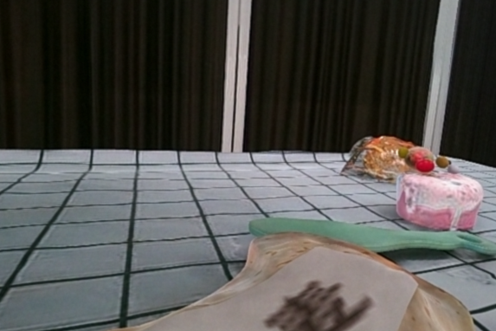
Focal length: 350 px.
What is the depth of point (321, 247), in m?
0.108
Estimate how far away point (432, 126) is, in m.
0.950
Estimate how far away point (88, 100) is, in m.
0.671
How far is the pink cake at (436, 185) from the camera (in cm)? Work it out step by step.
Actual span: about 5.9 cm
Edges: (427, 226), (444, 156)
Span in the image = sqrt((444 - 427)^2 + (226 - 156)^2) = 72 px
Distance from the camera = focal length * actual span / span in the image = 350 * 5.9 / 72 = 28.7 cm
